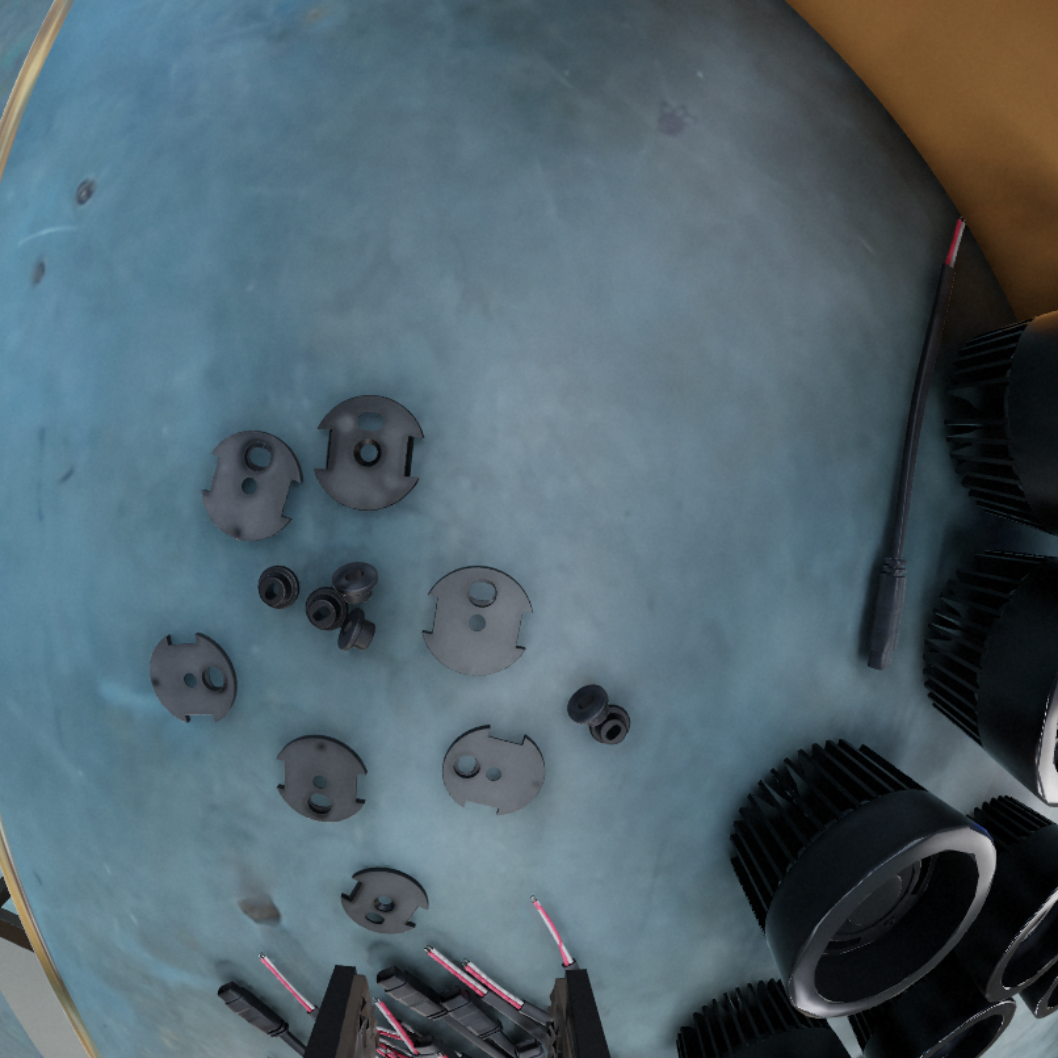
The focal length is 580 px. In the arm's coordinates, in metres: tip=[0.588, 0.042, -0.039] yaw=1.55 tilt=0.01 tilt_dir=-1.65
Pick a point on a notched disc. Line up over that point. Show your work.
Notched disc: pixel (355, 906)
Spot straight below the gripper: (467, 874)
Offset right in the image ≈ -0.031 m
Offset up in the image ≈ -0.012 m
Image right, in the arm's axes = (cos(yaw), sin(yaw)) = (cos(1.55), sin(1.55)) = (0.021, 1.000)
Image up, in the arm's axes = (-sin(yaw), cos(yaw)) = (-1.000, 0.021)
Move = offset right · image right + offset up · image up = -0.031 · (0.021, 1.000) + (-0.012) · (-1.000, 0.021) = (0.011, -0.031) m
Goal = tip + move = (0.588, 0.042) + (0.011, -0.031) = (0.599, 0.011) m
Length of the move = √(0.011² + (-0.031)²) = 0.033 m
Already lined up (within 0.02 m)? 0.033 ≥ 0.02, so no
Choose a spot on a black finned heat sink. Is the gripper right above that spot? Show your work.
Black finned heat sink: pixel (915, 877)
Spot straight below the gripper: (467, 874)
Offset right in the image ≈ 0.113 m
Offset up in the image ≈ 0.013 m
Image right, in the arm's axes = (cos(yaw), sin(yaw)) = (cos(1.55), sin(1.55)) = (0.021, 1.000)
Image up, in the arm's axes = (-sin(yaw), cos(yaw)) = (-1.000, 0.021)
Move = offset right · image right + offset up · image up = 0.113 · (0.021, 1.000) + 0.013 · (-1.000, 0.021) = (-0.011, 0.113) m
Goal = tip + move = (0.588, 0.042) + (-0.011, 0.113) = (0.577, 0.155) m
Length of the move = √((-0.011)² + 0.113²) = 0.114 m
Lined up (within 0.02 m)? 0.114 ≥ 0.02, so no
